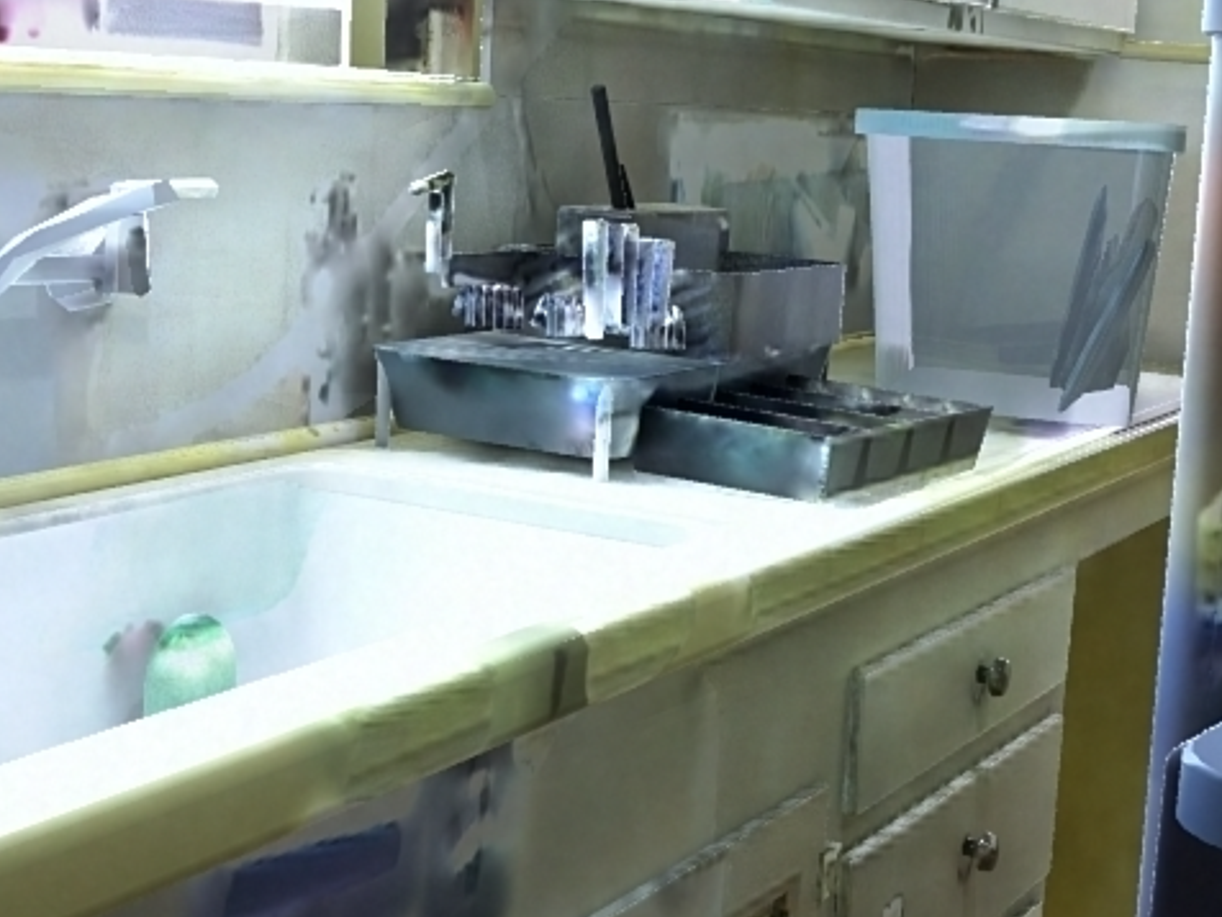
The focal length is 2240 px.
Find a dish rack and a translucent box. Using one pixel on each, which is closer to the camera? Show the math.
Dish rack: pixel (568, 332), depth ≈ 165.9 cm
Translucent box: pixel (1010, 312), depth ≈ 190.2 cm
Compare the depths: 165.9 < 190.2
Closer to the camera: dish rack
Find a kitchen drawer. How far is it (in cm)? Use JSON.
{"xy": [1020, 633], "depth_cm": 178.5}
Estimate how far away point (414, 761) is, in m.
0.971
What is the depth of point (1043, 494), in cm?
171.5
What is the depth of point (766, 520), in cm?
147.4
